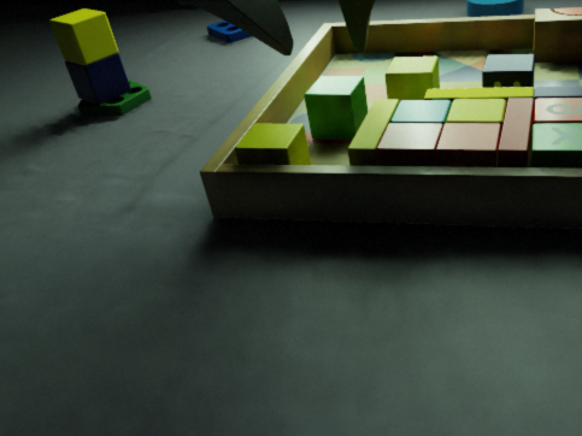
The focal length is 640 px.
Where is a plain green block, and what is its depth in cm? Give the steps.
Pixel: (336, 115)
Endpoints: (335, 76), (335, 139)
Span in pixels = 139 - 76 = 63 px
True span ≈ 3.9 cm
Distance from the camera = focal length × true span / span in pixels = 640 × 3.9 / 63 = 39.6 cm
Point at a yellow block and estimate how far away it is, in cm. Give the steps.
Pixel: (78, 39)
Endpoints: (75, 11), (92, 62)
Span in pixels = √((92 - 75)² + (62 - 11)²) = 54 px
True span ≈ 3.9 cm
Distance from the camera = focal length × true span / span in pixels = 640 × 3.9 / 54 = 46.2 cm
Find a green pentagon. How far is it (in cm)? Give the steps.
Pixel: (112, 105)
Endpoints: (81, 116), (147, 88)
Span in pixels = √((147 - 81)² + (116 - 88)²) = 72 px
True span ≈ 5.2 cm
Distance from the camera = focal length × true span / span in pixels = 640 × 5.2 / 72 = 46.2 cm
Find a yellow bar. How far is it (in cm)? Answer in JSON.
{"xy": [384, 111], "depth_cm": 34.4}
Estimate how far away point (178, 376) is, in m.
0.249
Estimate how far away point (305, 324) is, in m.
0.266
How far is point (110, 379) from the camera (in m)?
0.252
